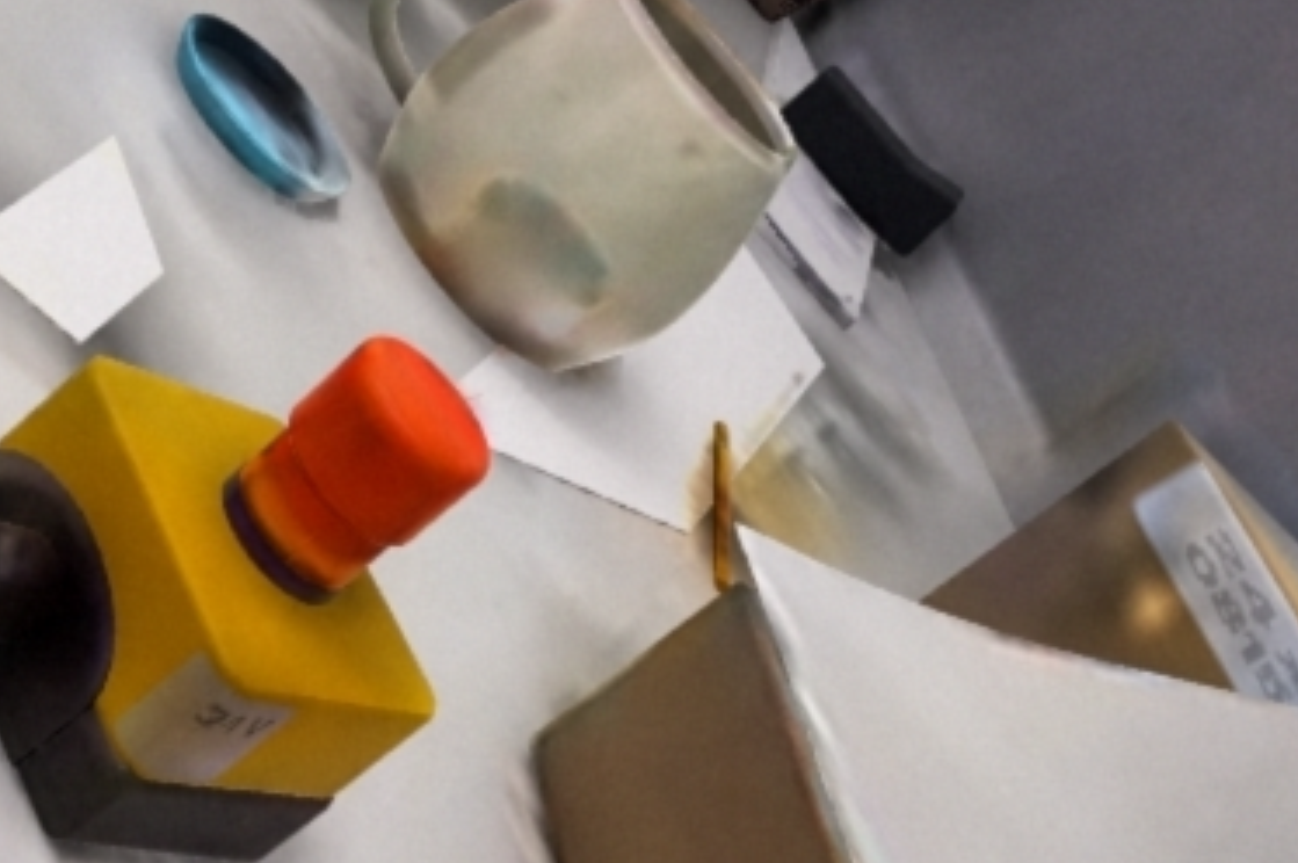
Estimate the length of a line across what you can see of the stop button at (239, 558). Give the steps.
Real span ≈ 11.8 cm
Edge pixels: (3, 750), (452, 386)
Span in pixels = √((452 − 3)² + (750 − 386)²) = 578 px
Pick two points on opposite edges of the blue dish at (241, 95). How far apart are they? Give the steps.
Real span ≈ 7.1 cm
Edge pixels: (181, 33), (342, 194)
Span in pixels = √((342 − 181)² + (194 − 33)²) = 228 px
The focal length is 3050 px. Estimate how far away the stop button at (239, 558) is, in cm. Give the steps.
Depth = focal length × real span ÷ span in pixels = 3050 × 11.8 ÷ 578 = 62.3 cm
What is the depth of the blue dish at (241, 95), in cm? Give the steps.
Depth = focal length × real span ÷ span in pixels = 3050 × 7.1 ÷ 228 = 95.0 cm
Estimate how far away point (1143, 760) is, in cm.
80.9
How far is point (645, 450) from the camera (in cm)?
104.6
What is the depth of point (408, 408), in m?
0.613
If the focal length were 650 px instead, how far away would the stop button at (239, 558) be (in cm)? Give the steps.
Depth = focal length × real span ÷ span in pixels = 650 × 11.8 ÷ 578 = 13.3 cm
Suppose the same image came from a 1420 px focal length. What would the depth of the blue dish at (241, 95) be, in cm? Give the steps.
Depth = focal length × real span ÷ span in pixels = 1420 × 7.1 ÷ 228 = 44.2 cm
